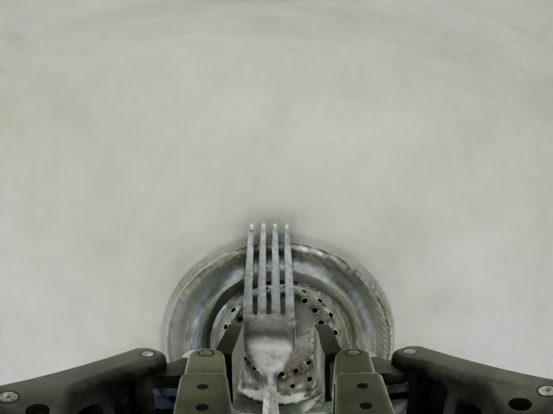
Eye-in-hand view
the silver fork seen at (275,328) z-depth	0.135 meters
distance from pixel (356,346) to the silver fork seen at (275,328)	0.046 meters
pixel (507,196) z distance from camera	0.128 meters
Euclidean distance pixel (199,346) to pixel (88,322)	0.064 meters
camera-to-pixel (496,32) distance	0.108 meters
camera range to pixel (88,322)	0.123 meters
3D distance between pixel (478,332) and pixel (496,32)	0.175 meters
